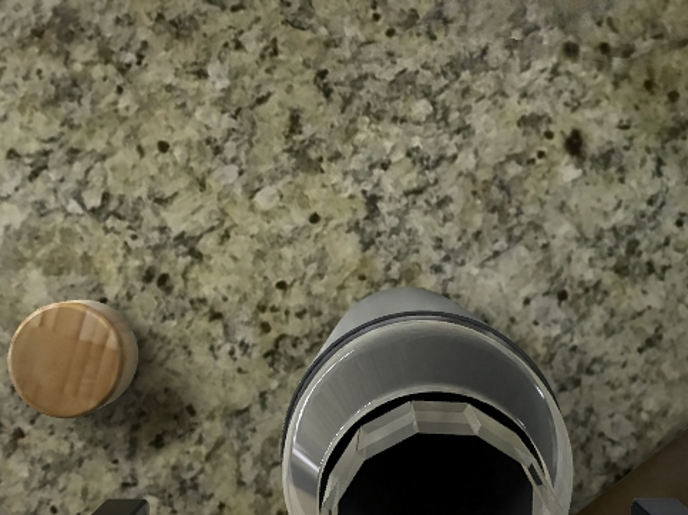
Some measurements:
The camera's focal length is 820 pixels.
- Distance from camera to the dark grey bottle at (423, 446): does it exceed 300 mm? Reply YES or NO.
- YES
- What's the distance between the dark grey bottle at (423, 446) and the surface at (386, 478)? I need it in millimetres. Tell me briefly.
- Roughly 56 mm.
- Looking at this photo, what's the depth of the surface at (288, 417)? I need it in millimetres. Answer in a sentence.
- The surface at (288, 417) sits about 207 mm away.
- Camera-to-surface at (247, 329) range? I need it in millimetres. Answer in a sentence.
- Its depth is about 372 mm.
